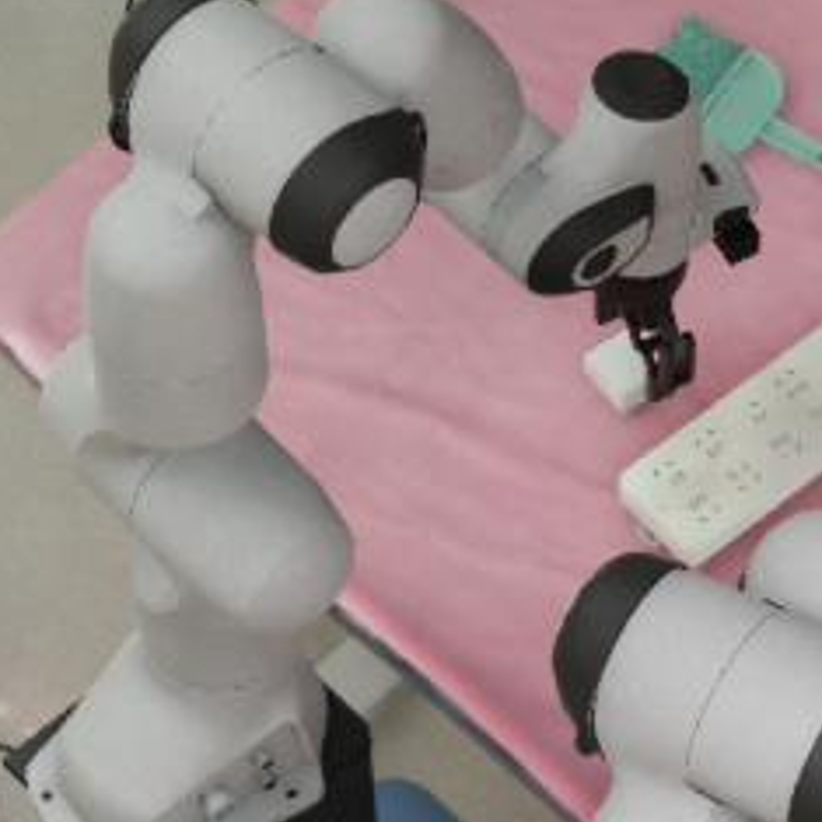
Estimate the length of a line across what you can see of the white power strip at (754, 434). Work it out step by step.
Physical size ≈ 9.6 cm
Edge pixels: (724, 395), (797, 492)
Size in pixels = √((797 - 724)² + (492 - 395)²) = 121 px
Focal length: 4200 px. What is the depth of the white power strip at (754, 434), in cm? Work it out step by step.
Depth = focal length · physical size / size in pixels = 4200 · 9.6 / 121 = 333.2 cm
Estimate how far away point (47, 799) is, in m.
3.018
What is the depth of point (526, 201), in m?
2.882
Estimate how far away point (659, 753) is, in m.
2.333
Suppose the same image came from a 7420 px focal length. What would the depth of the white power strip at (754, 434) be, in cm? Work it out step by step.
Depth = focal length · physical size / size in pixels = 7420 · 9.6 / 121 = 588.7 cm
